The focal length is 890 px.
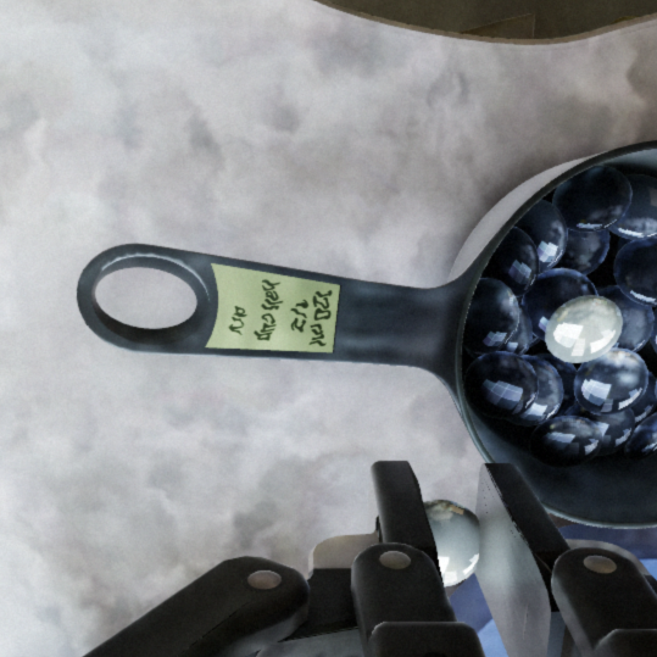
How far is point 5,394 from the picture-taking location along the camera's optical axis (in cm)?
22.6

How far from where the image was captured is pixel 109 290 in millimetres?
223

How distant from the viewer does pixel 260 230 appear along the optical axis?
0.223 metres

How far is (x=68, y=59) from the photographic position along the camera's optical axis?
213 mm

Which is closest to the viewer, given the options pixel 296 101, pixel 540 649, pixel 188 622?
pixel 188 622

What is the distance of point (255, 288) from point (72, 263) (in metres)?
0.058

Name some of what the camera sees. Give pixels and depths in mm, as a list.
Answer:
- small rounded bead (572,335): 206 mm

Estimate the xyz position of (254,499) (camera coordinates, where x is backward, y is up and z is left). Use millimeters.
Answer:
(-236, -46, 20)

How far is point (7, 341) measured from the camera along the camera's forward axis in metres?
0.223

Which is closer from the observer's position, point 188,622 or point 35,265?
point 188,622

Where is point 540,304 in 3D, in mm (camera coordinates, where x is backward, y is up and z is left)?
(-215, 5, -50)

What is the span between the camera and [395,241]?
8.92 inches

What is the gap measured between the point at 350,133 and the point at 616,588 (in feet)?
0.445

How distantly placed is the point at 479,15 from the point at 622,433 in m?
0.601

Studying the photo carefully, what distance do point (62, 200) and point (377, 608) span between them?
146 mm

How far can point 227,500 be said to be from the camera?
0.236 metres

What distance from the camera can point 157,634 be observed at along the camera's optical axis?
0.332 feet

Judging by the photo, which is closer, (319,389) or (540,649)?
(540,649)
